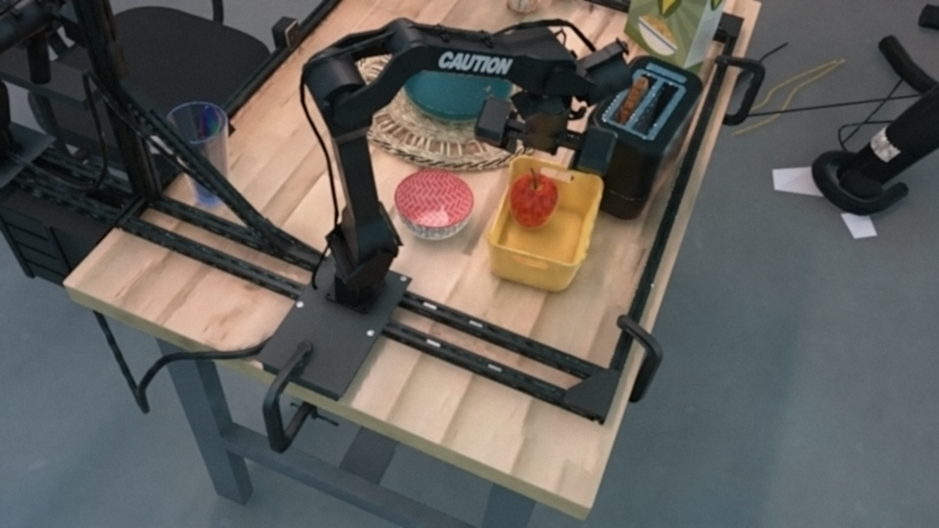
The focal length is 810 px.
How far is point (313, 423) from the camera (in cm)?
190.8
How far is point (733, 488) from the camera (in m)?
1.895
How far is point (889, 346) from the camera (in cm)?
218.8
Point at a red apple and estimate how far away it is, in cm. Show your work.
Position in the image: (529, 201)
Endpoints: (519, 224), (545, 175)
Span in pixels = √((545 - 519)² + (224 - 175)²) = 55 px
Physical span ≈ 8.5 cm
Distance from the camera = focal length · physical span / span in pixels = 810 · 8.5 / 55 = 125.2 cm
